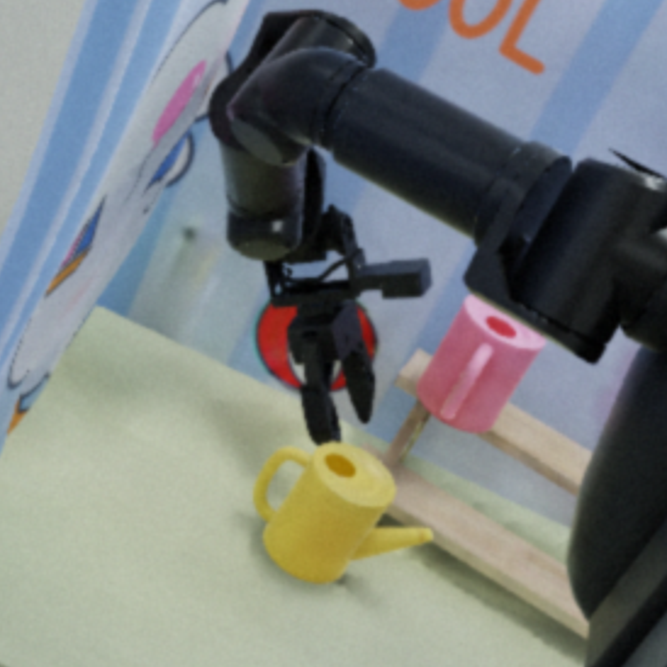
How far is the spot at pixel (266, 181) from the spot at pixel (595, 519)?
[1] 16 centimeters [2] 27 centimeters [3] 45 centimeters
[3] 45 centimeters
What's the camera depth reading for the yellow watering can at pixel (342, 519)?
[1] 147 centimeters [2] 314 centimeters [3] 670 centimeters [4] 69 centimeters
[1] 147 centimeters
which one closer to camera, the spot at pixel (595, 519) or the spot at pixel (115, 575)?
[1] the spot at pixel (115, 575) [2] the spot at pixel (595, 519)
[2] the spot at pixel (595, 519)
